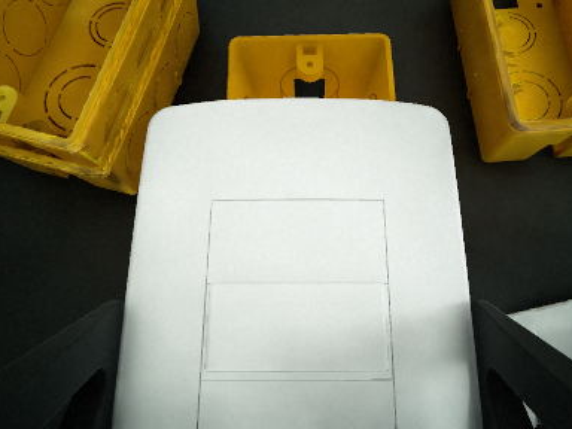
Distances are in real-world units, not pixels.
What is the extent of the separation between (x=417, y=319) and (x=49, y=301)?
0.561ft

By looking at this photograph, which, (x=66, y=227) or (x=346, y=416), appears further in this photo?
(x=66, y=227)

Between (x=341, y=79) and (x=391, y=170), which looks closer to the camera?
(x=391, y=170)

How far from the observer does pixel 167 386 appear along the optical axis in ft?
0.319

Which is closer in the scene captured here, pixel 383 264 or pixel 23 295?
pixel 383 264

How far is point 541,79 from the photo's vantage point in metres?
0.220

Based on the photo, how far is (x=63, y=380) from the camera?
80 millimetres

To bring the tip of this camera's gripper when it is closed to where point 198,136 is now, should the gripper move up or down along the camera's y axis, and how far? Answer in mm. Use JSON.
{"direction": "up", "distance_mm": 45}

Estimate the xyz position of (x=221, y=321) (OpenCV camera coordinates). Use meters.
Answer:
(-0.014, 0.023, 0.099)

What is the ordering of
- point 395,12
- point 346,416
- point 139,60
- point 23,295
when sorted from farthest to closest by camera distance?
point 395,12, point 23,295, point 139,60, point 346,416

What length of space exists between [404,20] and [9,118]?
19.1cm

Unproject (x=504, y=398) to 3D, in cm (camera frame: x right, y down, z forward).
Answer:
(4.5, 3.8, 9.1)

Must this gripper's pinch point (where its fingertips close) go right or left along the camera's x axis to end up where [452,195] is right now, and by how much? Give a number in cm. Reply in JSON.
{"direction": "right", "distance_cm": 3.8}

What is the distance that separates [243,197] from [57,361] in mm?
51

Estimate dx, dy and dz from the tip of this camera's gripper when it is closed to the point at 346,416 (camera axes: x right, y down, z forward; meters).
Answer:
(0.010, 0.017, -0.014)

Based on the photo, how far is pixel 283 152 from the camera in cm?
11.2

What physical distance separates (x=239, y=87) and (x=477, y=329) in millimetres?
136

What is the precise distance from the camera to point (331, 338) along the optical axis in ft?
0.316

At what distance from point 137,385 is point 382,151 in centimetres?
7.8

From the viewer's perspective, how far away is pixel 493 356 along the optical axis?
3.51 inches

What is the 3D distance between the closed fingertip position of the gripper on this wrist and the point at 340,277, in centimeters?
1.5

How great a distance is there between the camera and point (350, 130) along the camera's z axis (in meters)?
0.113

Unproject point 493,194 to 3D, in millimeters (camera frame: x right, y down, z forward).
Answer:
(98, -10, 208)

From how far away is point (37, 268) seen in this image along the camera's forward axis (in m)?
0.209

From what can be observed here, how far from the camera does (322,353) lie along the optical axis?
9.6cm

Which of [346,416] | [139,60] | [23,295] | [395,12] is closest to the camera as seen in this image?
[346,416]

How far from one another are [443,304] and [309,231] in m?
0.035
